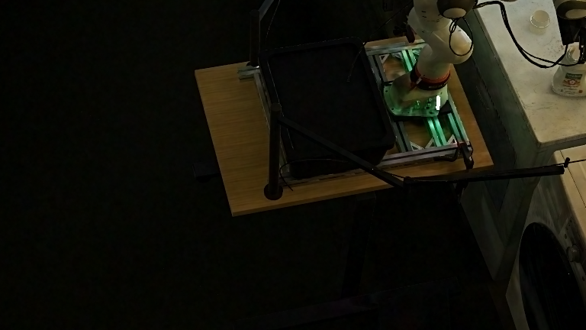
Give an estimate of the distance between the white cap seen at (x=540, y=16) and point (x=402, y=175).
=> 0.77 m
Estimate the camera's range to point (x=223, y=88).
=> 4.62 m
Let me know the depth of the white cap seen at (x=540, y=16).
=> 4.64 m
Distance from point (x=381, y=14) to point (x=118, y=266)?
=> 1.72 m
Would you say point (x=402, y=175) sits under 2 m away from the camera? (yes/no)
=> no
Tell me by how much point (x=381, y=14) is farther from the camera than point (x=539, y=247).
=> 1.55 m
